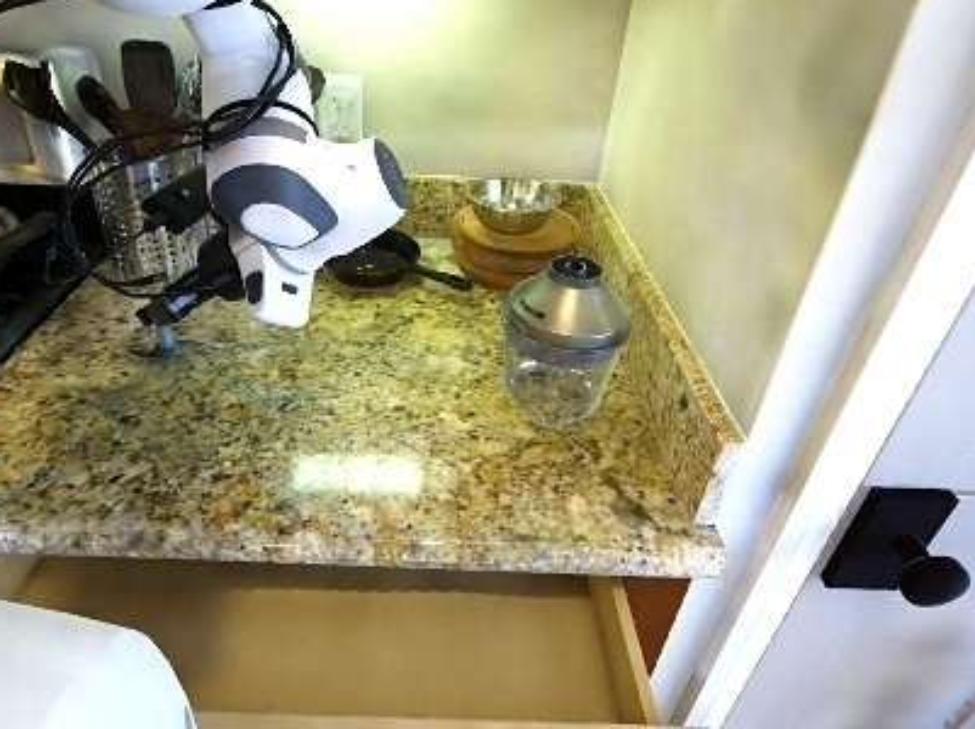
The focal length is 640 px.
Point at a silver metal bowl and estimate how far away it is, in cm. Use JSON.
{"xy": [509, 202], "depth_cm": 98.7}
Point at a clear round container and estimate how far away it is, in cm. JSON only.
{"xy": [538, 370], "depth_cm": 65.8}
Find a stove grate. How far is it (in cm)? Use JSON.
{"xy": [8, 334], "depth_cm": 77.3}
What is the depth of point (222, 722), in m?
0.475
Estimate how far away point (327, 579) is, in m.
0.688
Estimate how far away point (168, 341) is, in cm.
76.7
